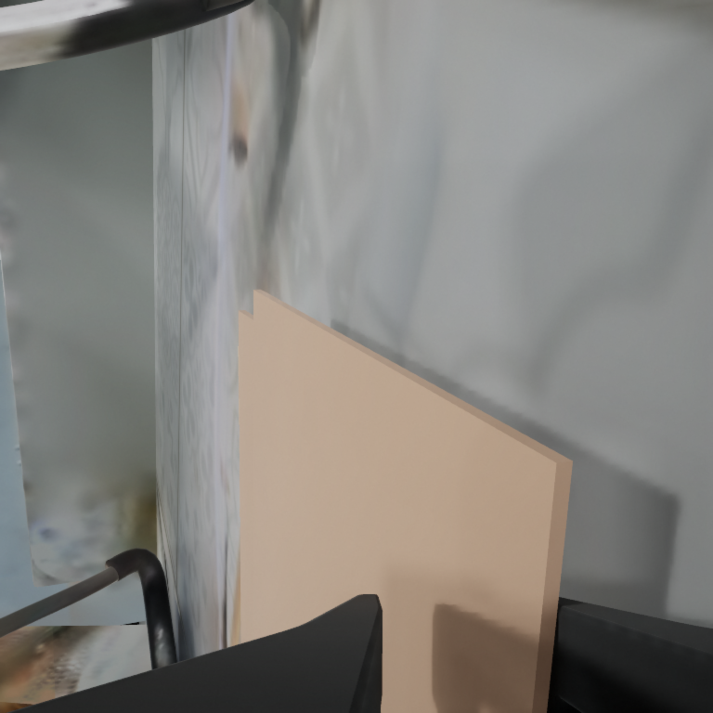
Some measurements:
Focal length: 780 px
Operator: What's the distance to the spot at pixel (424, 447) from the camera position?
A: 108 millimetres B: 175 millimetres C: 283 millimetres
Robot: A: 108 millimetres
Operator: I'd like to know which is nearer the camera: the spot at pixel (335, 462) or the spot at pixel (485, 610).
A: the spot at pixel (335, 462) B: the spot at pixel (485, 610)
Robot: B: the spot at pixel (485, 610)
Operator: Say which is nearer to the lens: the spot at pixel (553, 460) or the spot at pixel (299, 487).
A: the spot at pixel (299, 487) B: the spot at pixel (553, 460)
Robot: B: the spot at pixel (553, 460)
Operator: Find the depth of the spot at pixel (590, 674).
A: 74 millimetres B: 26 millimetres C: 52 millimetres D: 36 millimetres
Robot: A: 74 millimetres
